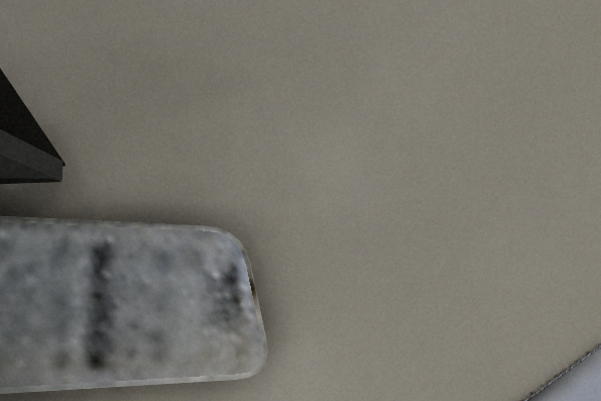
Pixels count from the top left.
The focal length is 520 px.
claw tip to the spot at pixel column 241, row 360 distance: 7 centimeters
